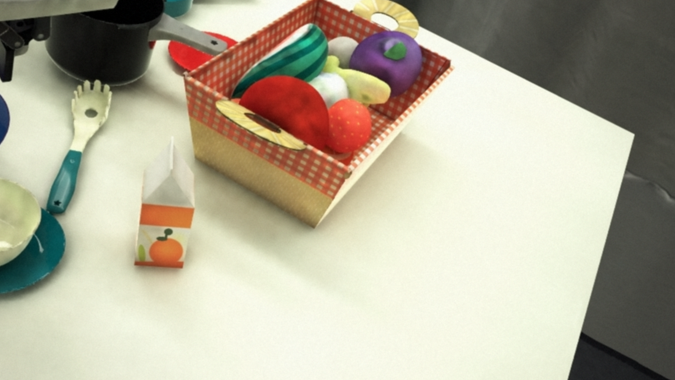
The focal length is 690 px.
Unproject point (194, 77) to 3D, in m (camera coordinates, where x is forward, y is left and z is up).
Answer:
(0.613, 0.128, 0.100)

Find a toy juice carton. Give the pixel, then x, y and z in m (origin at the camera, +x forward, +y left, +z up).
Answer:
[167,196], at (0.512, 0.127, -0.005)

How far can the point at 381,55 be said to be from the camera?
0.718 m

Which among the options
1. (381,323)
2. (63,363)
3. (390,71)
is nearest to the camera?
(63,363)

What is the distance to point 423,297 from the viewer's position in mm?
625

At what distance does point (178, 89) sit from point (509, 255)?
0.394 m

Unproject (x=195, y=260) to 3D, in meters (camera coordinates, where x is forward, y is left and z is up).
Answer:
(0.581, 0.120, -0.060)

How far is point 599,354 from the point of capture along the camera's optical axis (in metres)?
1.753

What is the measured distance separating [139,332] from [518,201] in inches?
17.76

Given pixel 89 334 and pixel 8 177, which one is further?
pixel 8 177

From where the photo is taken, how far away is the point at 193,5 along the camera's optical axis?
897 millimetres

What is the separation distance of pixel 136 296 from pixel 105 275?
3.2cm

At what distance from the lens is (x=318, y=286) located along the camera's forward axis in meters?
0.598

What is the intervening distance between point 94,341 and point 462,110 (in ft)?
1.839

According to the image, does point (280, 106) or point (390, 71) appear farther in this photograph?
point (390, 71)

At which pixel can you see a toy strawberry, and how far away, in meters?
[349,136], 0.647 meters

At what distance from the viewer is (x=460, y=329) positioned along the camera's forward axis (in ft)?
1.995

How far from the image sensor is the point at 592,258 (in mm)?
738

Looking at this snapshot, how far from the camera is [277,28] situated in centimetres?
72.6
